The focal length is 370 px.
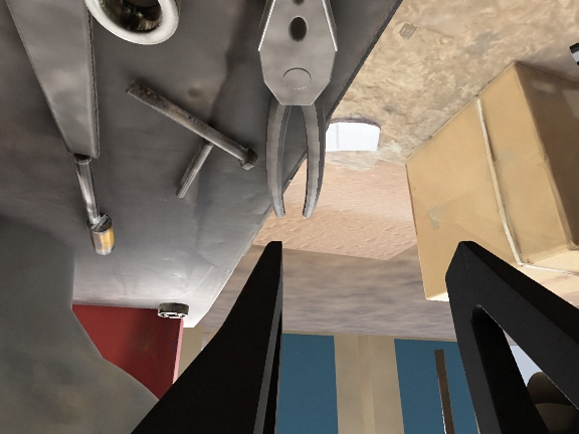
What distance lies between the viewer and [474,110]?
1.237 meters

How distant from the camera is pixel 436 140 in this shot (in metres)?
1.408

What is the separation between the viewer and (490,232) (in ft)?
3.632

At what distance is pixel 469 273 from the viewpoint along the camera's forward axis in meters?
0.082

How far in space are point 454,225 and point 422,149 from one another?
15.05 inches

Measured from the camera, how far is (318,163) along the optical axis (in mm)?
182

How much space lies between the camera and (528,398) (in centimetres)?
7.4

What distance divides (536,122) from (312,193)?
1069 mm

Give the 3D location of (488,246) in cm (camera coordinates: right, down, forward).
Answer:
(59.7, 8.9, 110.8)

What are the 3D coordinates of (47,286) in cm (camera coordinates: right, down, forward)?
(-18.2, 5.3, 28.0)

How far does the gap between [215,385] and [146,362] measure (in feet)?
1.792

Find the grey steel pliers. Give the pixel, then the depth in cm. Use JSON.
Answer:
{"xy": [297, 63], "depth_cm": 12.5}

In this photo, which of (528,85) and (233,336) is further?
(528,85)

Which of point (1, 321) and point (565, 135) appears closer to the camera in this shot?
point (1, 321)

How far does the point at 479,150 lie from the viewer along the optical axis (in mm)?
1190

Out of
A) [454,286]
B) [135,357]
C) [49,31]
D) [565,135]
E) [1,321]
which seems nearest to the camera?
[454,286]

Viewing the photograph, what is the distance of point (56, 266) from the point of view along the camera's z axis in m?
0.293

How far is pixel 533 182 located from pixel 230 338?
3.790 ft
